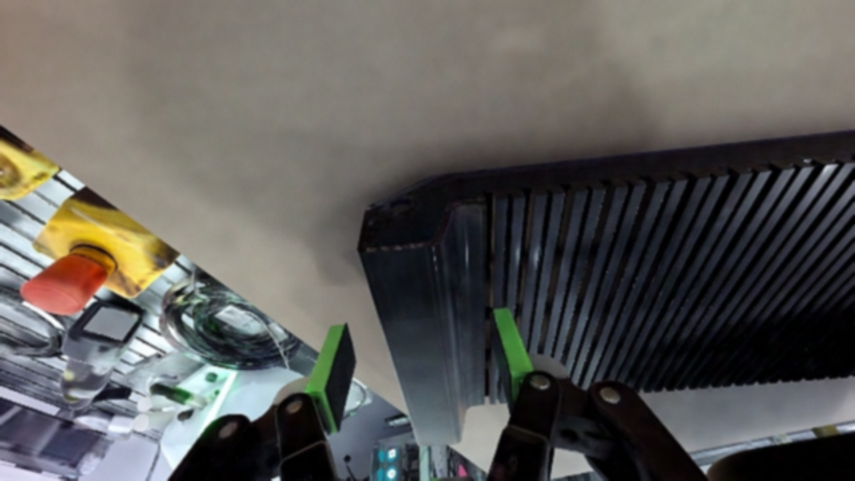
gripper-frame vertical shift to pixel (352, 26)	5 inches up
gripper-frame vertical shift to pixel (775, 59)	4 inches up
gripper-frame vertical shift to pixel (640, 378)	3 inches down
pixel (352, 26) L-R distance from jaws	1 inch left
depth at pixel (775, 59)	5 inches
